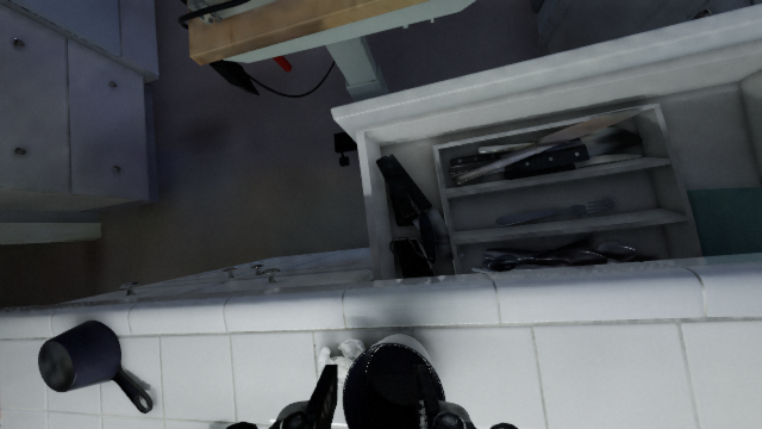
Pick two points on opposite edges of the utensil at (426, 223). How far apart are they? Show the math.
Actual span ≈ 19.7 cm
Opposite edges: (389, 156), (448, 262)
Span in the image = √((448 - 389)² + (262 - 156)²) = 121 px
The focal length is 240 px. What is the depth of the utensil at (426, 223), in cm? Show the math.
Distance from the camera = focal length × actual span / span in the image = 240 × 19.7 / 121 = 39.1 cm
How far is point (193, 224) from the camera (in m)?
1.463
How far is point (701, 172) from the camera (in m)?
0.342
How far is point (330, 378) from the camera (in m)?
0.123
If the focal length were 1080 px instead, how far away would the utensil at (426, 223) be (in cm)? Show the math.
Distance from the camera = focal length × actual span / span in the image = 1080 × 19.7 / 121 = 175.8 cm
